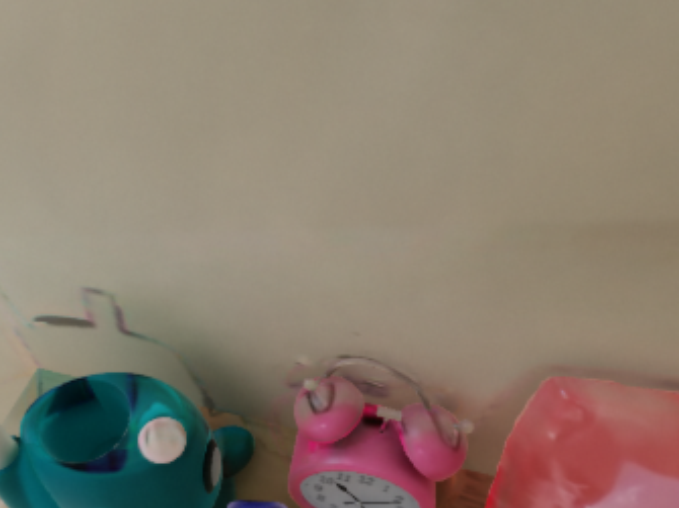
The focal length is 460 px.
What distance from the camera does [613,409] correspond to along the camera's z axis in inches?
9.06

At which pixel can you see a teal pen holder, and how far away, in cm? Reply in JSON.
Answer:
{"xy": [114, 466], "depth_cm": 20.7}

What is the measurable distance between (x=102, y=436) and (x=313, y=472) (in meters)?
0.143

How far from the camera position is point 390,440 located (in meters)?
0.259

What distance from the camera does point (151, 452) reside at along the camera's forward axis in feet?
0.700

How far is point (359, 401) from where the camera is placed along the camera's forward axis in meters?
0.256

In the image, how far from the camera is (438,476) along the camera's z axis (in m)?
0.245

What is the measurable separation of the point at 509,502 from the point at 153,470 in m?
0.189

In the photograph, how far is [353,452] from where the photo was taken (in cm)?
24.9

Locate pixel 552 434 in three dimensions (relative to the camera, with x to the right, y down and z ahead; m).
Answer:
(0.095, 0.086, 0.238)

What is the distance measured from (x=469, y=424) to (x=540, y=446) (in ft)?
0.105

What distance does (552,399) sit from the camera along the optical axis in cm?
23.7

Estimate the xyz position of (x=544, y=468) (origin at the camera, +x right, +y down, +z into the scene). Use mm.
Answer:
(94, 106, 243)

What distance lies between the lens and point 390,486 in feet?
0.841

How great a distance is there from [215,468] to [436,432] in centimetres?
12.8

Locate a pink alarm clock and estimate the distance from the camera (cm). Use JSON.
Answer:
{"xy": [392, 476], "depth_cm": 24.5}
